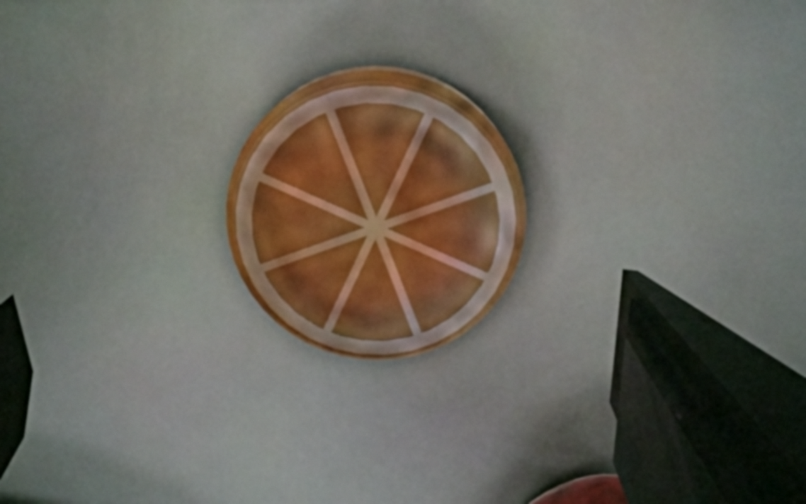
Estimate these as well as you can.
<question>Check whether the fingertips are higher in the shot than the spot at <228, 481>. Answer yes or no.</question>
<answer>yes</answer>
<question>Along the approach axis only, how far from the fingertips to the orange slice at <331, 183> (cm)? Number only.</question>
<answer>3</answer>
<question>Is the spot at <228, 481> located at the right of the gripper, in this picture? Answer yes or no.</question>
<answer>no</answer>
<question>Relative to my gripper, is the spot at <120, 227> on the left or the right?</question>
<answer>left</answer>
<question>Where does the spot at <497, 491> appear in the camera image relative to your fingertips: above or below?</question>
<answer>below</answer>
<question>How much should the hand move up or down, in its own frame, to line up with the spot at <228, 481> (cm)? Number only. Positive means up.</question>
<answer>-7</answer>
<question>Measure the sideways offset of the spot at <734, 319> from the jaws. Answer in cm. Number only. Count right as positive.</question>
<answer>8</answer>
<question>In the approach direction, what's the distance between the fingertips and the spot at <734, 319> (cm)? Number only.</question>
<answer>5</answer>
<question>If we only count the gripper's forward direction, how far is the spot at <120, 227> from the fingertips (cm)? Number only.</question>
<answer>5</answer>
